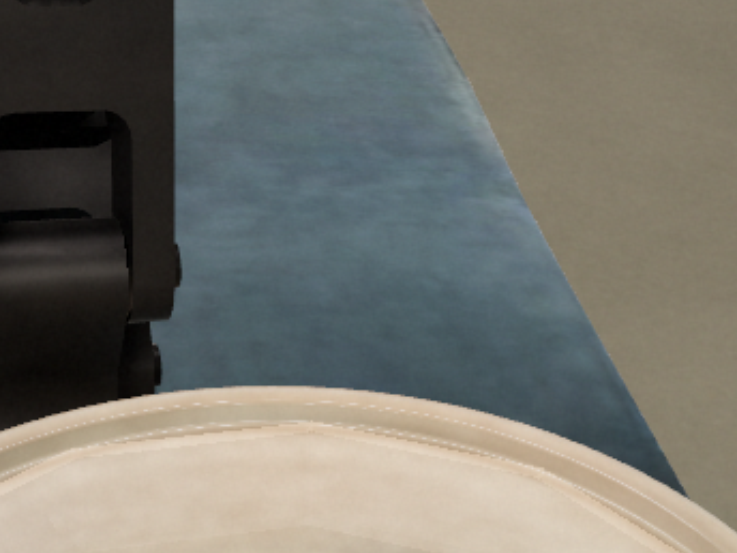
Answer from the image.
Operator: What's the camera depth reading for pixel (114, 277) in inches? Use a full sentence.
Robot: From the look of it, pixel (114, 277) is 7.7 inches from the camera.
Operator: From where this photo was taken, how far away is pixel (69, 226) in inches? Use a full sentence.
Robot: Pixel (69, 226) sits 7.7 inches from the camera.
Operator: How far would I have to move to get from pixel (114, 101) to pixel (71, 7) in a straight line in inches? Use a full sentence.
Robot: The 3D distance between pixel (114, 101) and pixel (71, 7) comes to 0.4 inches.
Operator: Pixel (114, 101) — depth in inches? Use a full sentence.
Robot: Looking through the camera, pixel (114, 101) is about 7.4 inches away.
